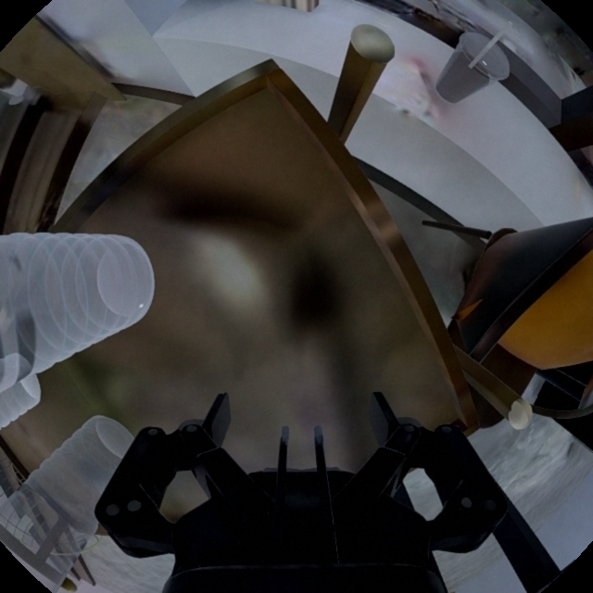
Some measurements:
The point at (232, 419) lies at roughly 174 mm from the camera.
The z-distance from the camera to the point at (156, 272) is 156 mm.
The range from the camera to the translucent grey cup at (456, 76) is 267 mm.
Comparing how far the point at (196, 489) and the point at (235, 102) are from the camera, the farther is the point at (196, 489).
